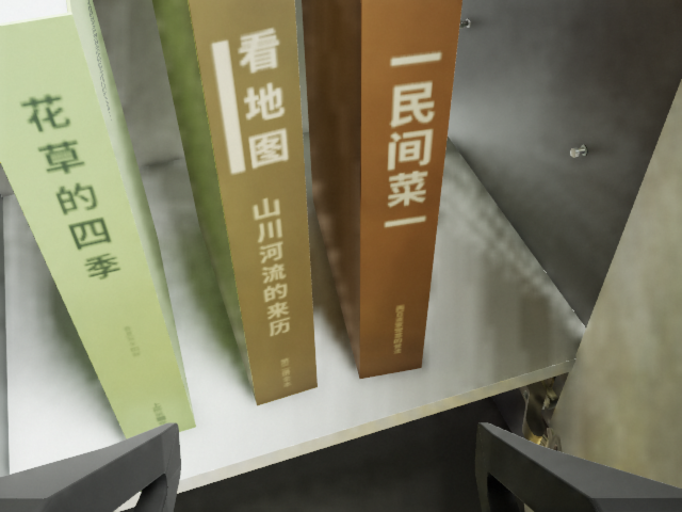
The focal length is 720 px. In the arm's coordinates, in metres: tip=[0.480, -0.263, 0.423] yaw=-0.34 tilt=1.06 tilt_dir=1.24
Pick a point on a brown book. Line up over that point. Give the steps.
Brown book: at (225, 109)
Spot straight below the gripper: below the image
Offset right in the image ≈ -0.043 m
Offset up in the image ≈ 0.149 m
Image right, in the arm's axes = (cos(yaw), sin(yaw)) = (cos(-0.34), sin(-0.34)) = (0.943, -0.333)
Image up, in the arm's axes = (-sin(yaw), cos(yaw)) = (0.333, 0.943)
Move = offset right × image right + offset up × image up = -0.043 × (0.943, -0.333) + 0.149 × (0.333, 0.943) = (0.009, 0.155) m
Target = tip + move = (0.480, -0.263) + (0.009, 0.155) = (0.489, -0.108) m
Distance to move = √(0.009² + 0.155²) = 0.155 m
Already lined up (within 0.02 m)? 0.155 ≥ 0.02, so no
